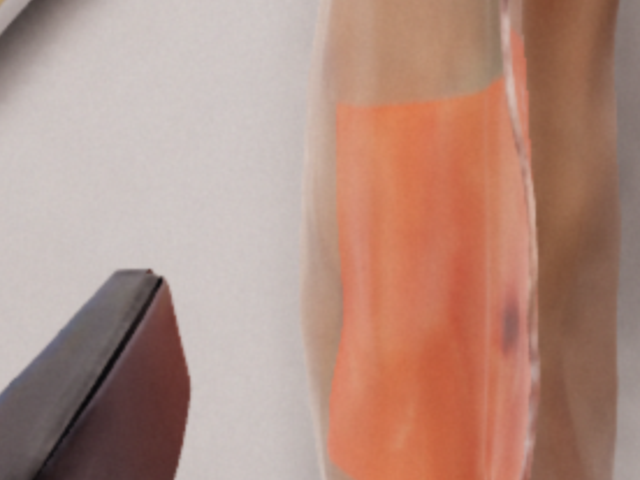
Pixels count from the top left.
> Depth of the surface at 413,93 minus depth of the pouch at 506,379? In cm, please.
2.0 cm
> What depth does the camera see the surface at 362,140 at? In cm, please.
14.3 cm
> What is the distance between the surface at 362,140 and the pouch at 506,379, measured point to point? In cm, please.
4.7 cm
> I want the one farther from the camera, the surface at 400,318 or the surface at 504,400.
the surface at 400,318
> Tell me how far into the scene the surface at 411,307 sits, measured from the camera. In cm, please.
13.9 cm
